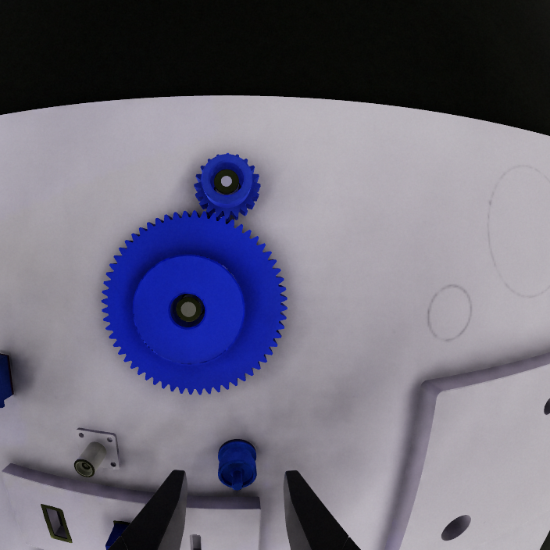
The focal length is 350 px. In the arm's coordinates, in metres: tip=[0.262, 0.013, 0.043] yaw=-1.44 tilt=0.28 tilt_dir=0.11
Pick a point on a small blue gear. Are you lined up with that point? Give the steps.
Small blue gear: pixel (236, 163)
Going straight down, the gripper lands at: (235, 458)
Offset right in the picture ~ 0.000 m
Offset up in the picture ~ 0.104 m
Picture right, in the arm's axes = (cos(yaw), sin(yaw)) = (cos(-1.44), sin(-1.44)) = (0.130, -0.991)
Picture up, in the arm's axes = (-sin(yaw), cos(yaw)) = (0.991, 0.130)
Move = offset right * picture right + offset up * picture up = 0.000 * (0.130, -0.991) + 0.104 * (0.991, 0.130) = (0.103, 0.014) m
Goal = tip + move = (0.262, 0.013) + (0.103, 0.014) = (0.365, 0.027) m
Length of the move = sqrt(0.103**2 + 0.014**2) = 0.104 m
Lined up (within 0.02 m)? 0.104 >= 0.02, so no
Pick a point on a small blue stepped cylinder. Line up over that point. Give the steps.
Small blue stepped cylinder: pixel (233, 461)
Going straight down, the gripper lands at: (235, 458)
Offset right in the picture ~ 0.000 m
Offset up in the picture ~ 0.005 m
Picture right, in the arm's axes = (cos(yaw), sin(yaw)) = (cos(-1.44), sin(-1.44)) = (0.130, -0.991)
Picture up, in the arm's axes = (-sin(yaw), cos(yaw)) = (0.991, 0.130)
Move = offset right * picture right + offset up * picture up = 0.000 * (0.130, -0.991) + 0.005 * (0.991, 0.130) = (0.005, 0.001) m
Goal = tip + move = (0.262, 0.013) + (0.005, 0.001) = (0.267, 0.014) m
Length of the move = sqrt(0.005**2 + 0.001**2) = 0.005 m
Lined up before moving (within 0.02 m)? 0.005 < 0.02, so yes
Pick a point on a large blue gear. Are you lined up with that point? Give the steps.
Large blue gear: pixel (205, 246)
Going straight down, the gripper lands at: (235, 458)
Offset right in the picture ~ -0.010 m
Offset up in the picture ~ 0.079 m
Picture right, in the arm's axes = (cos(yaw), sin(yaw)) = (cos(-1.44), sin(-1.44)) = (0.130, -0.991)
Picture up, in the arm's axes = (-sin(yaw), cos(yaw)) = (0.991, 0.130)
Move = offset right * picture right + offset up * picture up = -0.010 * (0.130, -0.991) + 0.079 * (0.991, 0.130) = (0.077, 0.020) m
Goal = tip + move = (0.262, 0.013) + (0.077, 0.020) = (0.339, 0.033) m
Length of the move = sqrt(0.077**2 + 0.020**2) = 0.080 m
Lined up (within 0.02 m)? 0.080 >= 0.02, so no
